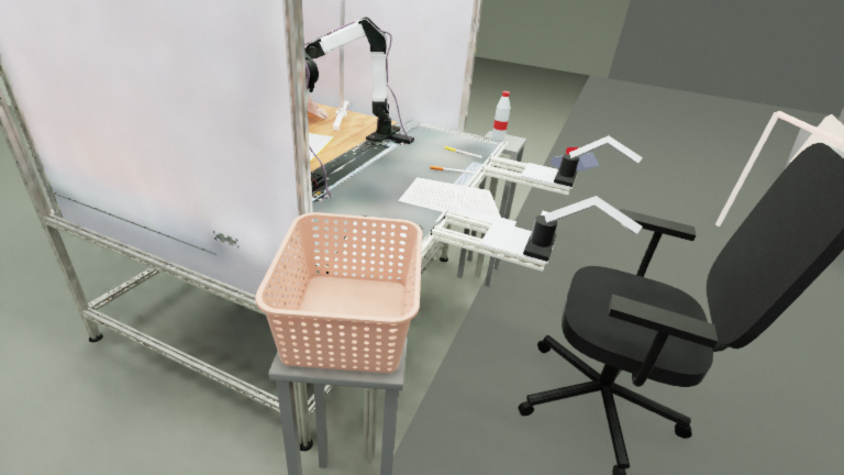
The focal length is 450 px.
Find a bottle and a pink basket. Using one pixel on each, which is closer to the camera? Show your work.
Bottle: pixel (501, 124), depth ≈ 200.5 cm
Pink basket: pixel (335, 320), depth ≈ 78.3 cm
Compare the depths: 78.3 < 200.5
Closer to the camera: pink basket
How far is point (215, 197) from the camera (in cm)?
118.6
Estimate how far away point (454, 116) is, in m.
2.12
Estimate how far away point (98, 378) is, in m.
1.71
